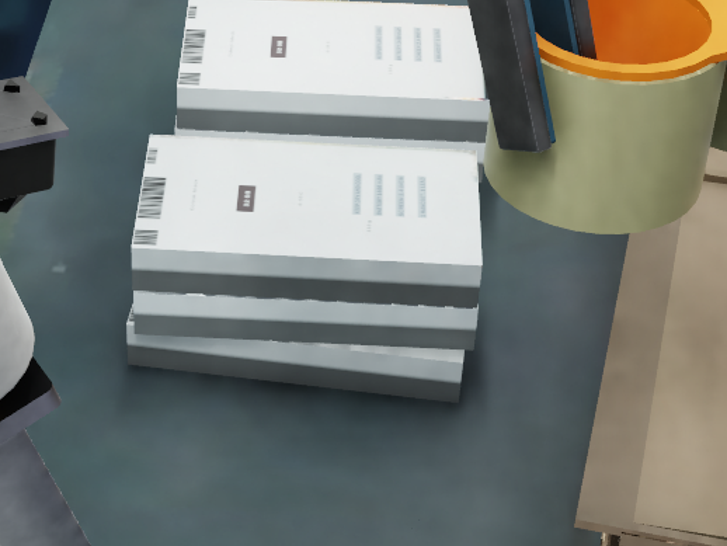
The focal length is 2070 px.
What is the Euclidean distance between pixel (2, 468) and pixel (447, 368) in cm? 46.0cm
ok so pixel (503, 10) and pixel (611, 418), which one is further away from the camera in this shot pixel (611, 418)
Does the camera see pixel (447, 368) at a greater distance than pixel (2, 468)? yep
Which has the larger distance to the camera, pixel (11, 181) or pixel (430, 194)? pixel (430, 194)
